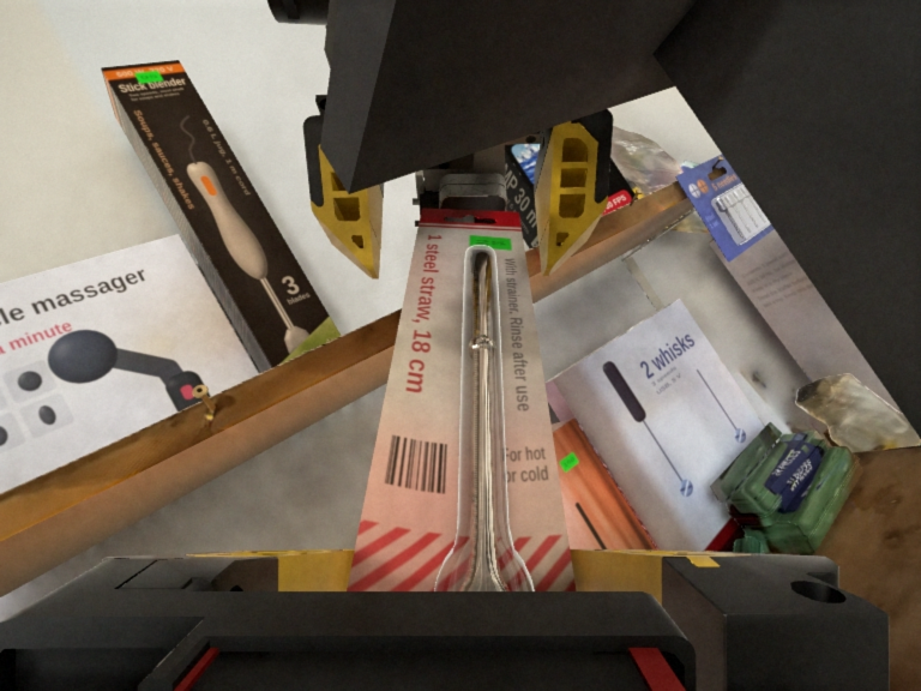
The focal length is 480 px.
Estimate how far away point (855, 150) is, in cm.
9.8
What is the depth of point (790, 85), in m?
0.10
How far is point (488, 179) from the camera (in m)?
0.30
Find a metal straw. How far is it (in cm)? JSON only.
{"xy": [456, 362], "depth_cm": 17.5}
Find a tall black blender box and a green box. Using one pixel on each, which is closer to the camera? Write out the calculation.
Tall black blender box: pixel (149, 119), depth ≈ 44.6 cm
Green box: pixel (794, 449), depth ≈ 58.7 cm
Compare the depths: 44.6 < 58.7
Closer: tall black blender box
